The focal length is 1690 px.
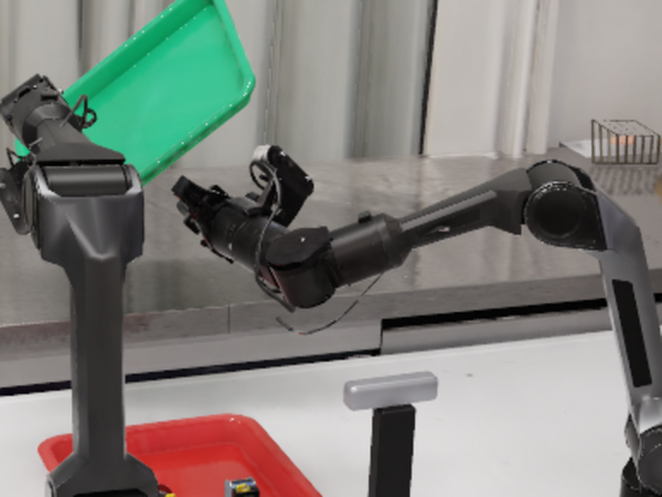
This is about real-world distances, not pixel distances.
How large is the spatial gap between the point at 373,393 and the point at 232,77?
52.9 cm

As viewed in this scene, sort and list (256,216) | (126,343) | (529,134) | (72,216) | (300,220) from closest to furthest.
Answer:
(72,216), (256,216), (126,343), (300,220), (529,134)

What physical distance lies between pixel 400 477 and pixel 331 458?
0.375m

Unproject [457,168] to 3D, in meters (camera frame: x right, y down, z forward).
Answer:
(0.204, -0.129, 2.740)

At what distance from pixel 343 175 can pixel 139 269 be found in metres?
0.549

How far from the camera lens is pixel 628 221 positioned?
1.610 meters

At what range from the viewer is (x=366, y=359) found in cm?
221.1

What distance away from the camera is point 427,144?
2.838m

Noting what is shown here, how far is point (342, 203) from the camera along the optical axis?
2534mm

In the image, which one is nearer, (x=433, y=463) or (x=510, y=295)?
(x=433, y=463)

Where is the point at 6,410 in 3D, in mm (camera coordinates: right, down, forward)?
(-389, 194, 2010)

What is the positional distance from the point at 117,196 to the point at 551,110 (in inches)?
61.64

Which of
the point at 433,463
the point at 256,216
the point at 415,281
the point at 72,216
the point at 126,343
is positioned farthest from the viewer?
the point at 415,281

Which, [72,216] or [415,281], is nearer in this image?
[72,216]

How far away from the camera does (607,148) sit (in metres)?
2.807

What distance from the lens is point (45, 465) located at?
1816 millimetres

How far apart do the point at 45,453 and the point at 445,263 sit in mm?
689

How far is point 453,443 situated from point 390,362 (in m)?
0.242

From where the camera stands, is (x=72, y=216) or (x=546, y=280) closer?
(x=72, y=216)

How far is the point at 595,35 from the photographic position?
2.886 metres

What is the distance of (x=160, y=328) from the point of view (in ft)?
6.844

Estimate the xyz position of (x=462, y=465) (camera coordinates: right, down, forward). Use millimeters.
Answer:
(151, 249, 1932)

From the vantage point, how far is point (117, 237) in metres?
1.435
